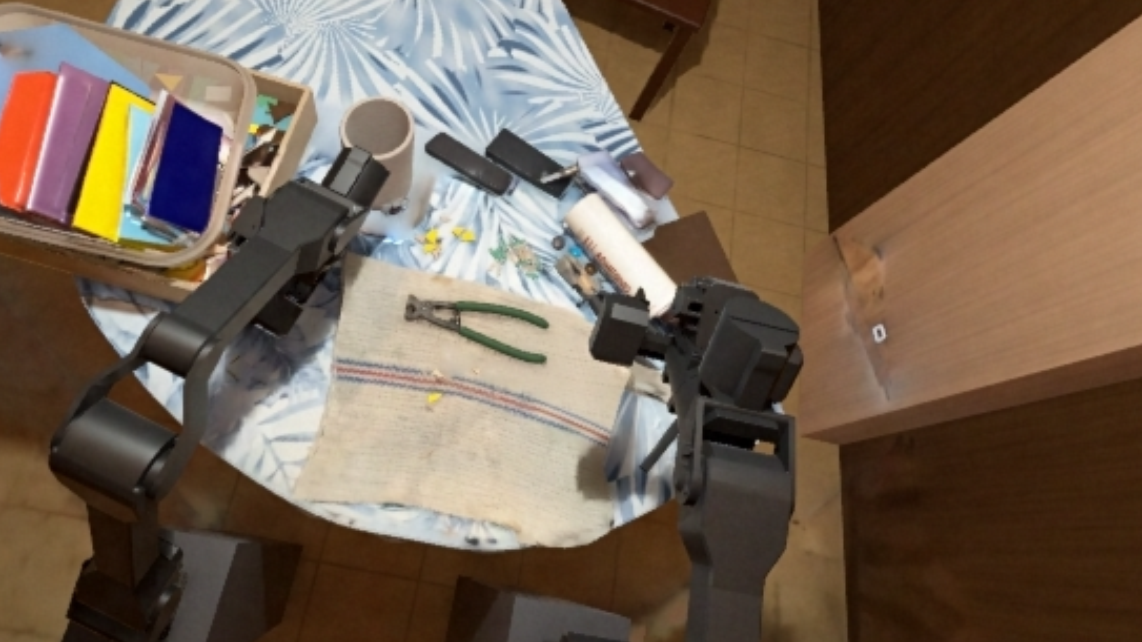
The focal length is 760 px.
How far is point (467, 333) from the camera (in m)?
0.974
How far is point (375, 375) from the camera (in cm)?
94.9
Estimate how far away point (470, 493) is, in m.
0.912
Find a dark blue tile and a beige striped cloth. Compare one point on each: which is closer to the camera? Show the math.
Dark blue tile: at (173, 182), depth ≈ 81.2 cm
Beige striped cloth: at (373, 449), depth ≈ 91.4 cm
Compare the depths: 81.2 < 91.4
Answer: dark blue tile
